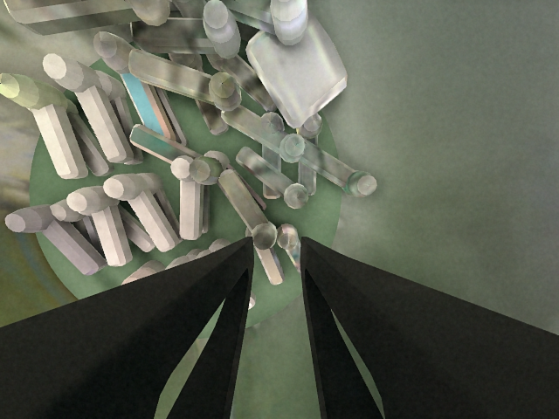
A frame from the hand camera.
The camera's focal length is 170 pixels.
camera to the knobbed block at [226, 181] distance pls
In camera coordinates, the knobbed block at [226, 181] has a depth of 91mm.

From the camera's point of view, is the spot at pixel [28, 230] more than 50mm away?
yep

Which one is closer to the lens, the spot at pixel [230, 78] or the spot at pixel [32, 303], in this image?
The spot at pixel [230, 78] and the spot at pixel [32, 303] differ in depth, and the closer of them is the spot at pixel [230, 78].

